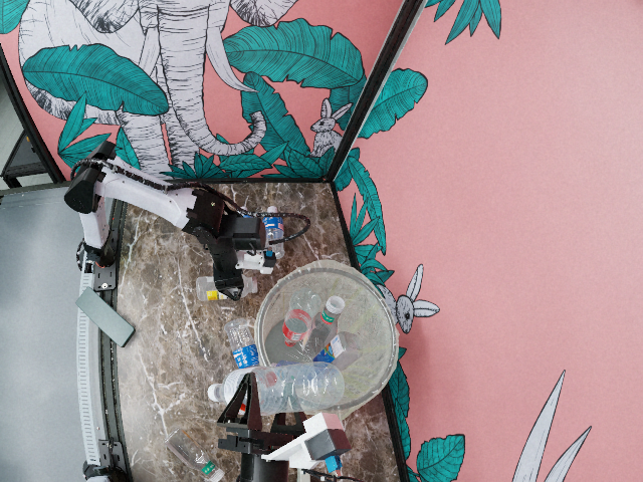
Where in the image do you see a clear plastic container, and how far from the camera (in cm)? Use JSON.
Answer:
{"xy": [175, 438], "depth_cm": 51.9}

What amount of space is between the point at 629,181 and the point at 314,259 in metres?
0.807

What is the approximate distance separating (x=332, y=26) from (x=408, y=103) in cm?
27.0

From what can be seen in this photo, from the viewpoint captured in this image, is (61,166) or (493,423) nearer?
(493,423)

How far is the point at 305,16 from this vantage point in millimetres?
545

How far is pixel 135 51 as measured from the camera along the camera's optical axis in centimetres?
49.8

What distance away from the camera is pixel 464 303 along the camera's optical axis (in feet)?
1.774

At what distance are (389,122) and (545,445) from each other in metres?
0.821

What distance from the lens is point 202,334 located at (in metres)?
0.709

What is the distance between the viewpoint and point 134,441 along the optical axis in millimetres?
516

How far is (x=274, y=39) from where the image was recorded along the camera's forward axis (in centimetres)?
58.6

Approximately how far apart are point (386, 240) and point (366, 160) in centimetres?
26.0

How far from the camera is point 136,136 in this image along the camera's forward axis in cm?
73.0

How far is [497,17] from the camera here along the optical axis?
363 mm

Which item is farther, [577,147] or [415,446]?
[415,446]

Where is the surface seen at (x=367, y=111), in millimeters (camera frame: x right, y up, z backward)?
(138, 389, -829)

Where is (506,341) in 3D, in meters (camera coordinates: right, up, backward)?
(0.330, -0.180, -0.435)

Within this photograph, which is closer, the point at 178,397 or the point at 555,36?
the point at 555,36

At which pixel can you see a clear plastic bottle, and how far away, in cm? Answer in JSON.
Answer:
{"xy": [325, 390], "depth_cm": 27.6}
